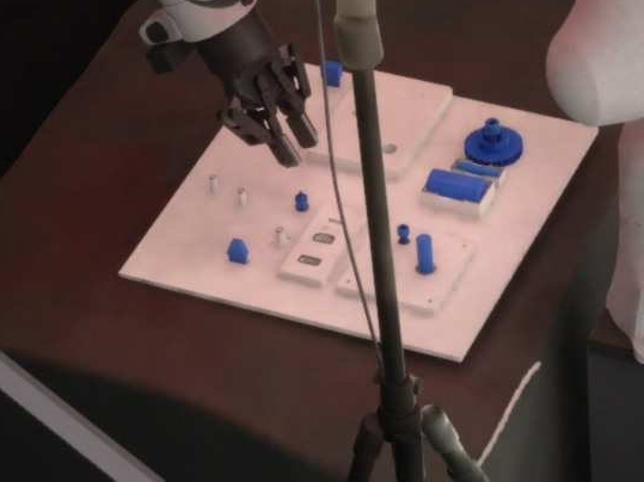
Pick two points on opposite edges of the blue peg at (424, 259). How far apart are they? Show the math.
Real size ≈ 4.4 cm
Opposite edges: (423, 233), (426, 274)
Apparent size = √((426 - 423)² + (274 - 233)²) = 41 px
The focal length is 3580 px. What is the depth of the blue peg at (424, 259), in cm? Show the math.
Distance from the camera = focal length × real size / apparent size = 3580 × 4.4 / 41 = 384.2 cm
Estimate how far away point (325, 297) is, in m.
3.656
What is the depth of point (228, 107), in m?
3.645
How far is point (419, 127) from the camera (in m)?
3.829
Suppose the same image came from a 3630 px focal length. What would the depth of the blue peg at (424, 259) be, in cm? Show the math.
Distance from the camera = focal length × real size / apparent size = 3630 × 4.4 / 41 = 389.6 cm
